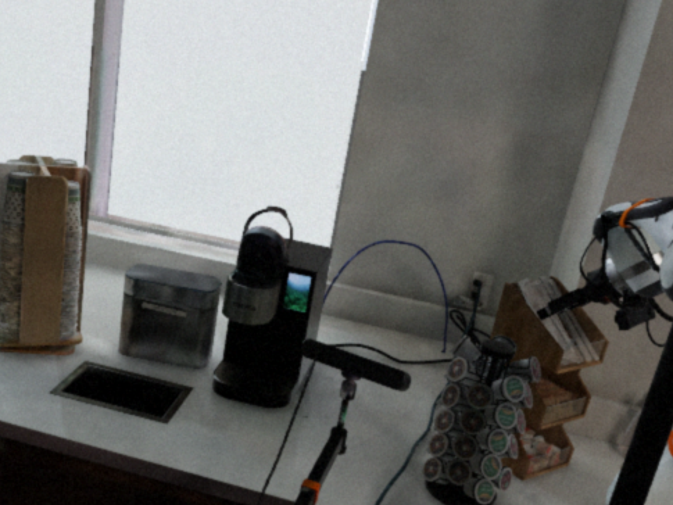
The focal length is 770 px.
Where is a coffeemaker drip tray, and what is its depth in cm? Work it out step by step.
Position in the image: (233, 382)
Edge pixels: (213, 377), (292, 396)
Span in pixels = √((292 − 213)² + (396 − 377)²) = 81 px
Real span ≈ 19.8 cm
Depth = focal length × real span / span in pixels = 770 × 19.8 / 81 = 188.2 cm
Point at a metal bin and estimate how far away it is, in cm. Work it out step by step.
Position in the image: (151, 337)
Edge pixels: (122, 309), (216, 322)
Span in pixels = √((216 − 122)² + (322 − 309)²) = 95 px
Real span ≈ 24.3 cm
Depth = focal length × real span / span in pixels = 770 × 24.3 / 95 = 197.0 cm
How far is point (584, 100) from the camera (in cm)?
212.7
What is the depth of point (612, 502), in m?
0.703
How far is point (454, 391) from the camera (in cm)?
152.1
